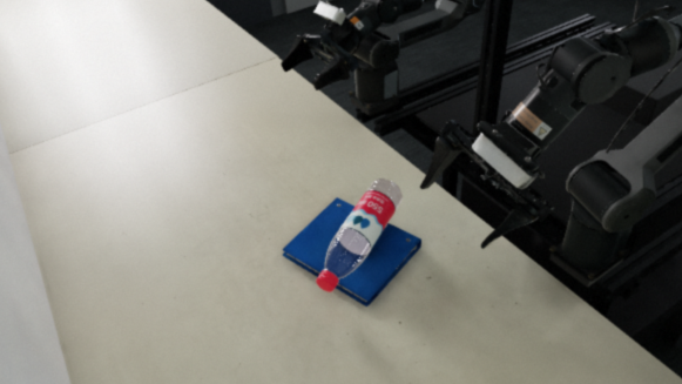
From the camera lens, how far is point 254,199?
105.4 cm

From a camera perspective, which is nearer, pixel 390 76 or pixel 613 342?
pixel 613 342

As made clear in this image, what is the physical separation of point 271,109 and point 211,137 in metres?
0.163

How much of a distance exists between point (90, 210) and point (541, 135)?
33.99 inches

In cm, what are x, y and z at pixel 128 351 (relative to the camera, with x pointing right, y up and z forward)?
(-32.0, -24.1, 81.7)

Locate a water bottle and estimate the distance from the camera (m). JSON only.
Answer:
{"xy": [360, 234], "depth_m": 0.858}

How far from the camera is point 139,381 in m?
0.779

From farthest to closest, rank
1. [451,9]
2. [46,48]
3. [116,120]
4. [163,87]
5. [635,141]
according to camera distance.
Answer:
[46,48], [163,87], [116,120], [451,9], [635,141]

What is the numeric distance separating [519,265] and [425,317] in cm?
18.9

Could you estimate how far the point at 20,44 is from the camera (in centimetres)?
168.5

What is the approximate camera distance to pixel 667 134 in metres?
0.692

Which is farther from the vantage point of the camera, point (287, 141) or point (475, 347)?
point (287, 141)

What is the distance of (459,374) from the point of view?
0.747 metres

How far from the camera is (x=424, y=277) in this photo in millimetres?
877

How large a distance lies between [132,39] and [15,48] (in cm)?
36.1

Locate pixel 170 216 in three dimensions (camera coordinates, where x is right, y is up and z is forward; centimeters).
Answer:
(-32.7, -4.7, 103.5)

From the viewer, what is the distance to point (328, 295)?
0.866 m

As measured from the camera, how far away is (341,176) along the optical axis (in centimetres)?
108.5
